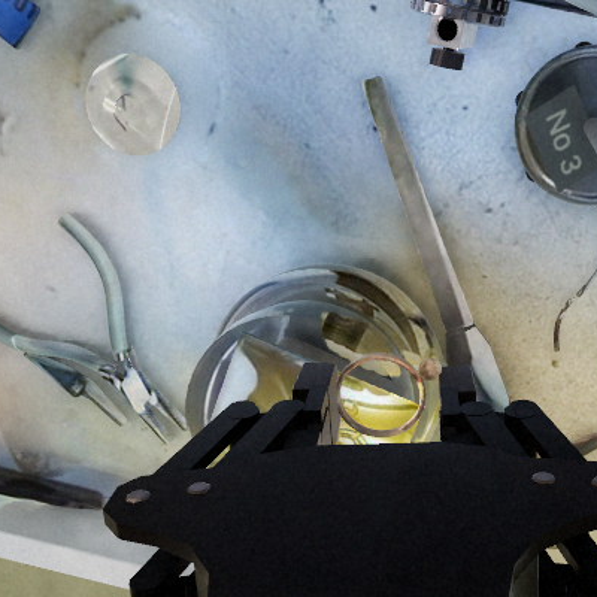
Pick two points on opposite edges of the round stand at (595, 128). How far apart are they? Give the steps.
True size ≈ 7.2 cm
Endpoints: (595, 44), (595, 205)
Size in the image = 205 - 44 = 161 px
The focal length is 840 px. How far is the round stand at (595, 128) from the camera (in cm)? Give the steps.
Depth = focal length * true size / size in the image = 840 * 7.2 / 161 = 37.6 cm
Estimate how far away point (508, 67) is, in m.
0.394
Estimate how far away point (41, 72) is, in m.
0.426
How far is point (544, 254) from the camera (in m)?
0.416
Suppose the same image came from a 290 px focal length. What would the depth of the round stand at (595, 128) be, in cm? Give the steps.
Depth = focal length * true size / size in the image = 290 * 7.2 / 161 = 13.0 cm
